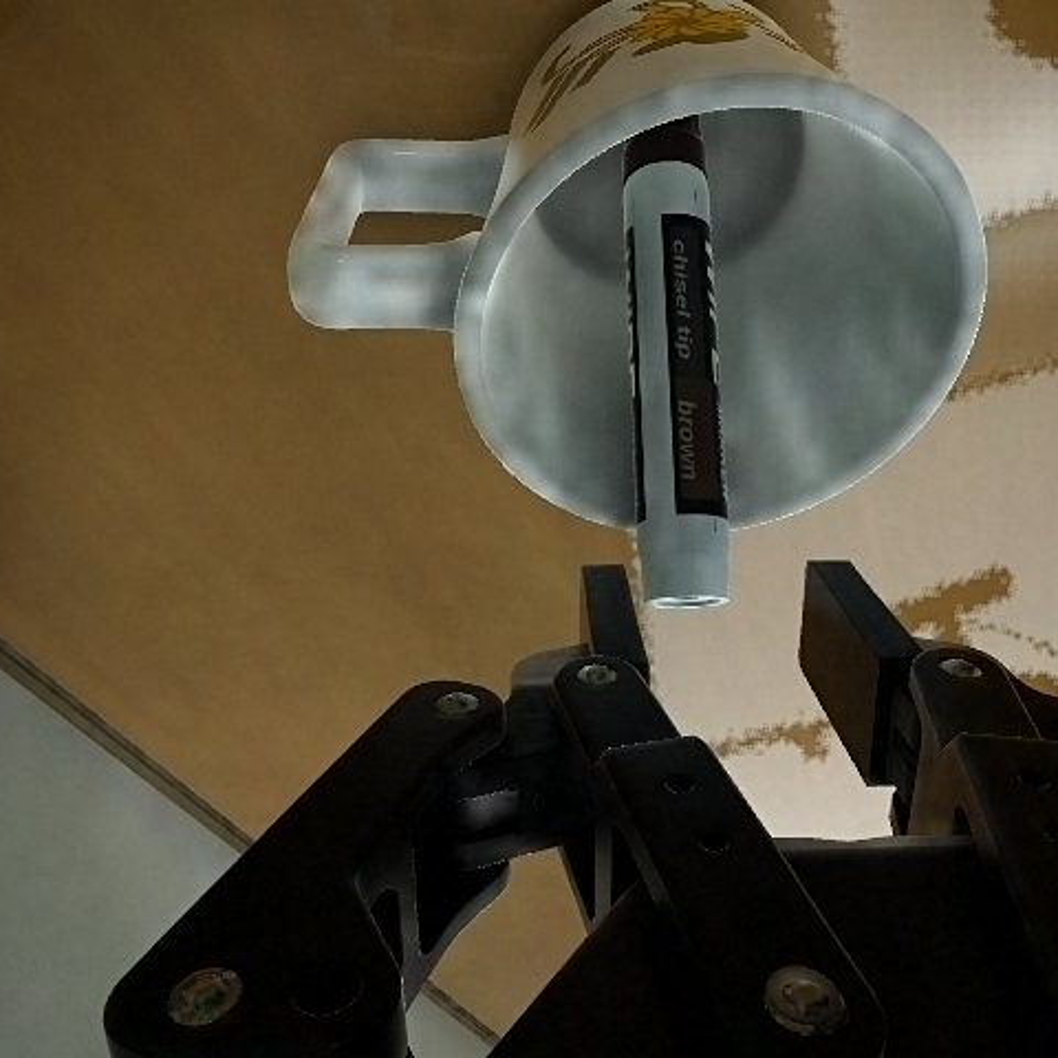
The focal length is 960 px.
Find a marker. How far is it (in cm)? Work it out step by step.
Pixel: (675, 497)
Edge pixels: (662, 161), (687, 608)
Apparent span = √((687 − 662)² + (608 − 161)²) = 448 px
Physical span ≈ 9.4 cm
Distance = focal length × physical span / apparent span = 960 × 9.4 / 448 = 20.1 cm
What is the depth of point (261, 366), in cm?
28.1
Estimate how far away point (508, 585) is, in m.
0.352
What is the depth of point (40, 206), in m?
0.244
